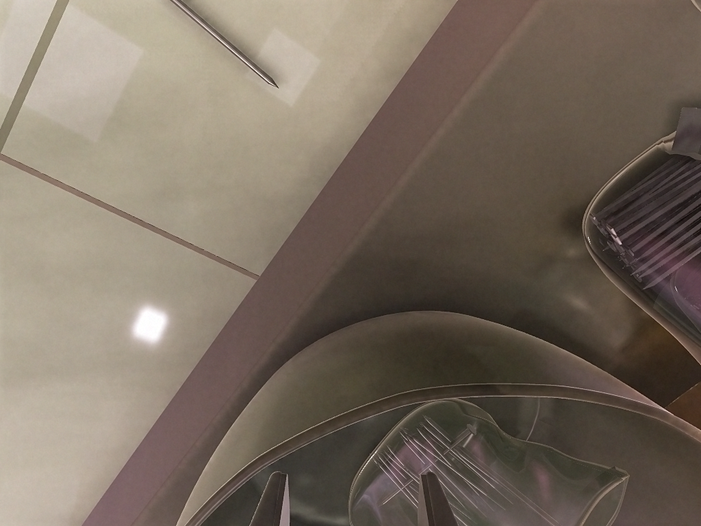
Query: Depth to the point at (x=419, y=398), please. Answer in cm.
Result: The point at (x=419, y=398) sits about 16.8 cm away.
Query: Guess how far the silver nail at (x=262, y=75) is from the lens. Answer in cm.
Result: Around 25.9 cm.
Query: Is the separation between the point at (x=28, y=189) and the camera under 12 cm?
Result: nope
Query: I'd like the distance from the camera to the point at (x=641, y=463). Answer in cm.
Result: Approximately 27.5 cm.
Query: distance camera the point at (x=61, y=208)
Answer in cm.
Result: Close to 27.9 cm.
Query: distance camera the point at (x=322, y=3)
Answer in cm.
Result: I'd say 25.0 cm.
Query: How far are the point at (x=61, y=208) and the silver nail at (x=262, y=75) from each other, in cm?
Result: Around 12.3 cm.
